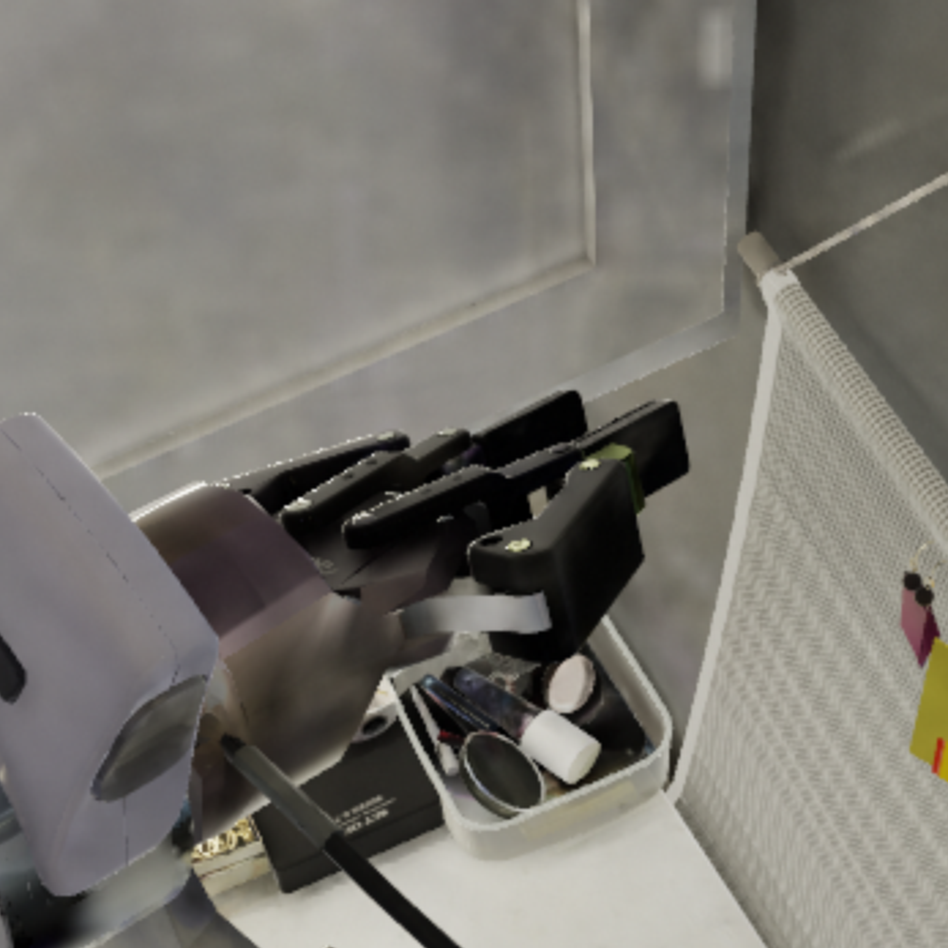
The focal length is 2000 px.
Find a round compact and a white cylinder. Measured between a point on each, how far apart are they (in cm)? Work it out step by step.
Round compact: at (501, 758), depth: about 124.1 cm
White cylinder: at (550, 728), depth: about 124.3 cm
Offset across the image: about 3.6 cm
Depth offset = 124.3 - 124.1 = 0.2 cm
Total distance = sqrt(offset across the image^2 + depth offset^2) = sqrt(3.6^2 + 0.2^2) = 3.6 cm
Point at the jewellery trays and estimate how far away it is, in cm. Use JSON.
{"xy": [241, 856], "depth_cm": 121.3}
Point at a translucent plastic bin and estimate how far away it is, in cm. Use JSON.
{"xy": [583, 801], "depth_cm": 122.8}
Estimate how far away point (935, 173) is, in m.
0.676
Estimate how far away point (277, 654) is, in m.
0.437
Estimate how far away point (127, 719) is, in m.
0.370
